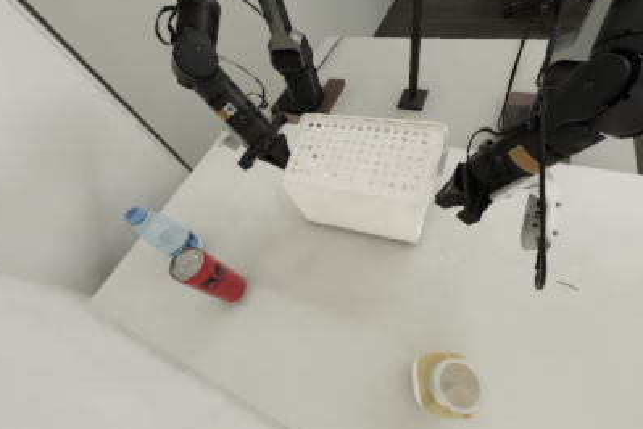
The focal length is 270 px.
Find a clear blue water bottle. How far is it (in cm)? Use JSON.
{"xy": [168, 244], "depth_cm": 51.8}
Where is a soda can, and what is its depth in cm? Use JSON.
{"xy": [215, 284], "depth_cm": 44.2}
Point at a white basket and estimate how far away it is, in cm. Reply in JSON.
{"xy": [392, 208], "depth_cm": 41.2}
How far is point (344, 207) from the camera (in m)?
0.462
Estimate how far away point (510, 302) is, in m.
0.433
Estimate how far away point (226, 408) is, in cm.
38.3
